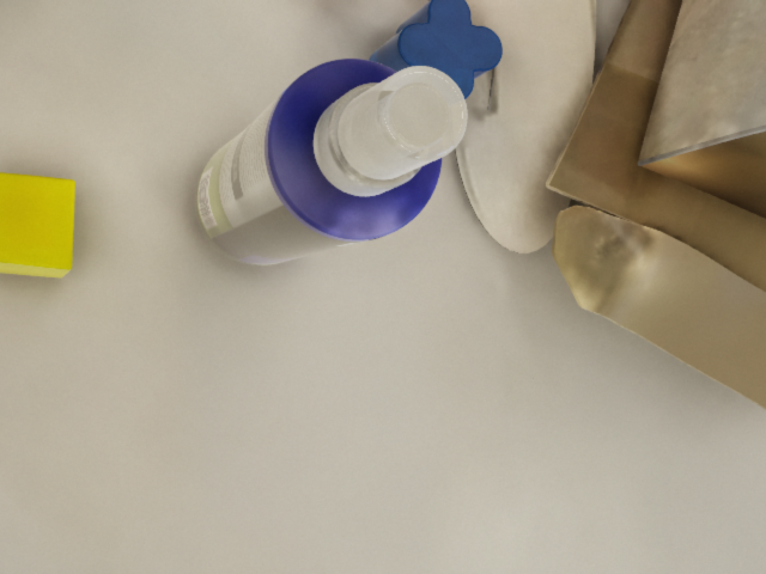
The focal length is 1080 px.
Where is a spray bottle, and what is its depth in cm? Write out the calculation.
Location: (261, 194)
Opposite edges: (274, 101), (348, 245)
Apparent span = sqrt((348 - 274)^2 + (245 - 101)^2) = 162 px
True span: about 4.5 cm
Distance from the camera = focal length * true span / apparent span = 1080 * 4.5 / 162 = 30.0 cm
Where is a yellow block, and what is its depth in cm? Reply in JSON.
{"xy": [29, 207], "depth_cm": 37.6}
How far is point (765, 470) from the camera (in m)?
0.49
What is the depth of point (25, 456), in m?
0.40
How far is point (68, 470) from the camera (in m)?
0.41
